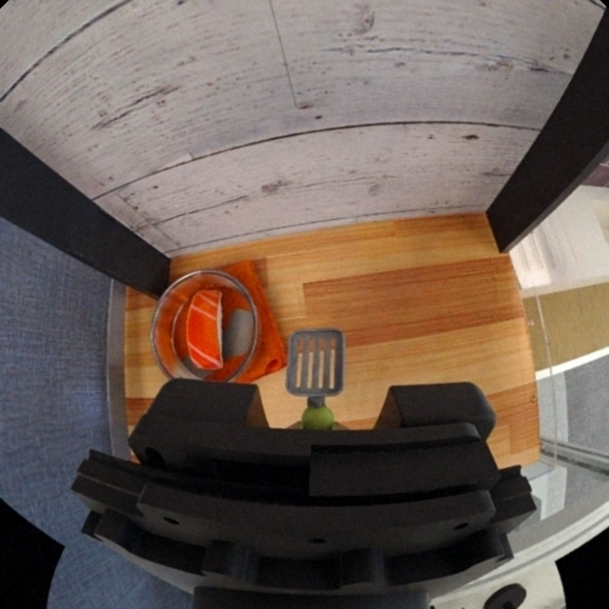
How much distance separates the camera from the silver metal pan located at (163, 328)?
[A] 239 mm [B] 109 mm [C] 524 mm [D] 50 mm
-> [A] 239 mm
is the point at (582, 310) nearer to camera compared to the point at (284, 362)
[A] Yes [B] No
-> [B] No
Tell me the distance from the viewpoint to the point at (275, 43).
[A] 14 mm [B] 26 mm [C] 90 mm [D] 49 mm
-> [C] 90 mm
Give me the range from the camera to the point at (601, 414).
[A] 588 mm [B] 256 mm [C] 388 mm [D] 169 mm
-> [A] 588 mm
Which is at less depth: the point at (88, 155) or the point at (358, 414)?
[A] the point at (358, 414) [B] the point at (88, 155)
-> [B] the point at (88, 155)
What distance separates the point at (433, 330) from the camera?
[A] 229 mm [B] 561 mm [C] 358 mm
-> [A] 229 mm
